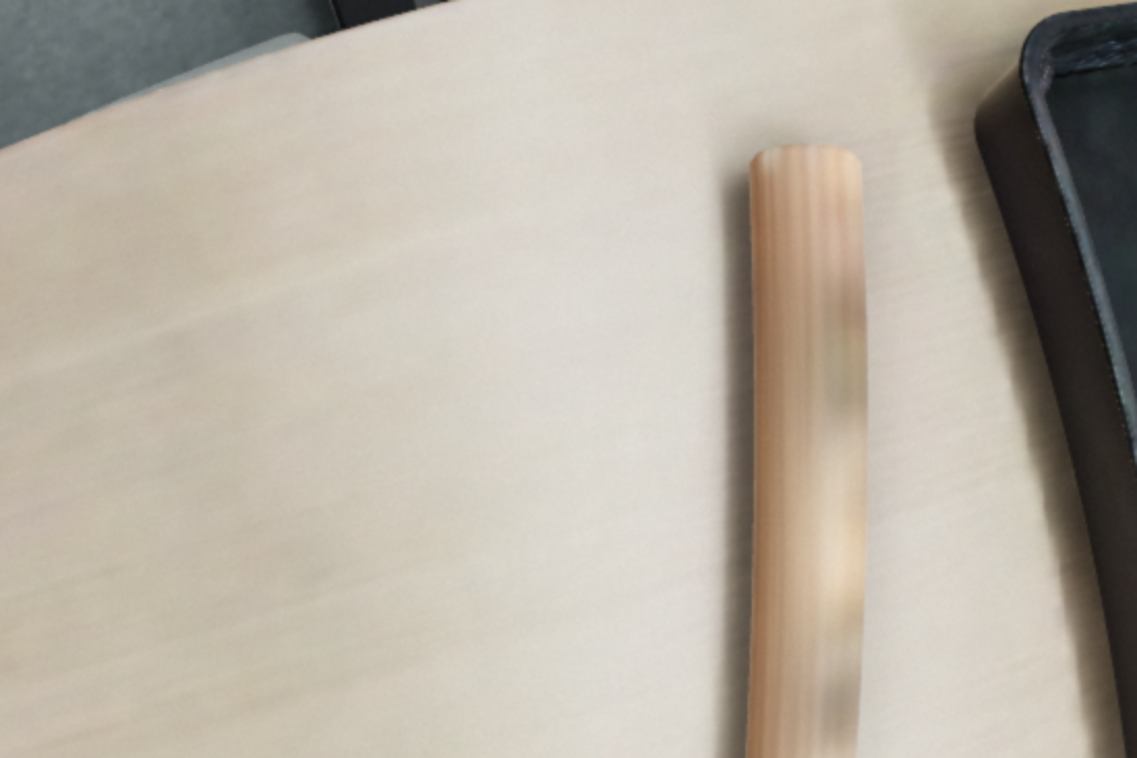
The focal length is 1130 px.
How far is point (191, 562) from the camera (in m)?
0.27
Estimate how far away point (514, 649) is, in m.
0.27
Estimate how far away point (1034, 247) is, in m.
0.25
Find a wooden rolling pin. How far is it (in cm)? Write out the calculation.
Position in the image: (802, 715)
Endpoints: (751, 636), (863, 639)
Span in pixels = sqrt((863 - 751)**2 + (639 - 636)**2) = 112 px
Real span ~ 2.6 cm
Depth = focal length * real span / span in pixels = 1130 * 2.6 / 112 = 26.2 cm
